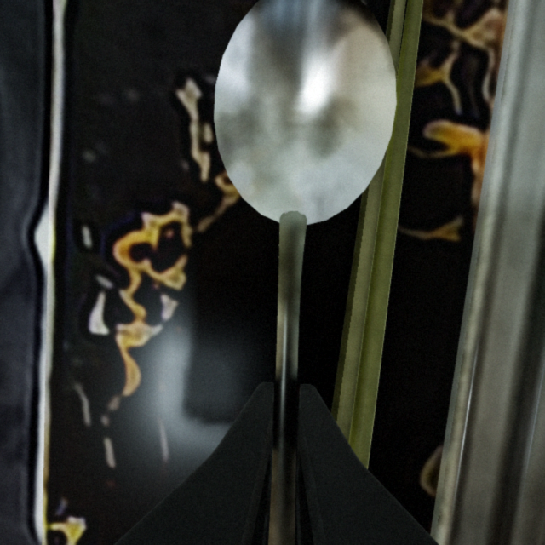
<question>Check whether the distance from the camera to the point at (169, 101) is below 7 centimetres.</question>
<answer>no</answer>
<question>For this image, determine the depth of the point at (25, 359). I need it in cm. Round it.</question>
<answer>15 centimetres</answer>
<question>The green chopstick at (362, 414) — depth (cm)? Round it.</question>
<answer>14 centimetres</answer>
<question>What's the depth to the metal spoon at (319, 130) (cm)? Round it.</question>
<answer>10 centimetres</answer>
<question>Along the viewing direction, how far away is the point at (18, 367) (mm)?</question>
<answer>150 millimetres</answer>
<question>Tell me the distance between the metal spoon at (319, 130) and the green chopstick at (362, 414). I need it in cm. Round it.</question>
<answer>9 centimetres</answer>
